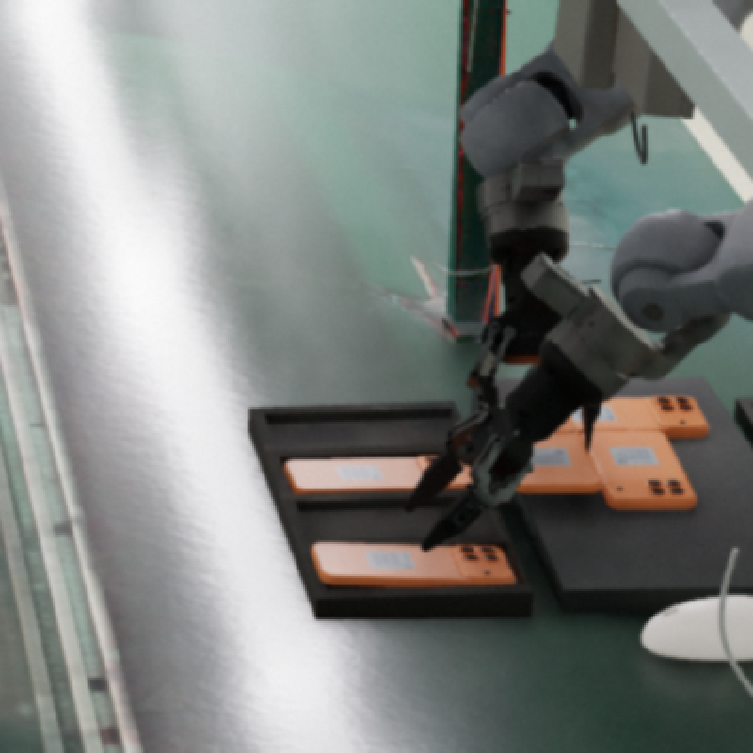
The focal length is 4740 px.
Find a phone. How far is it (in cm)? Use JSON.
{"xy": [343, 569], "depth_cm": 389.4}
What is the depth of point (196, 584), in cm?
392.6
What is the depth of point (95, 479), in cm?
415.2
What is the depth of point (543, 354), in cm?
387.7
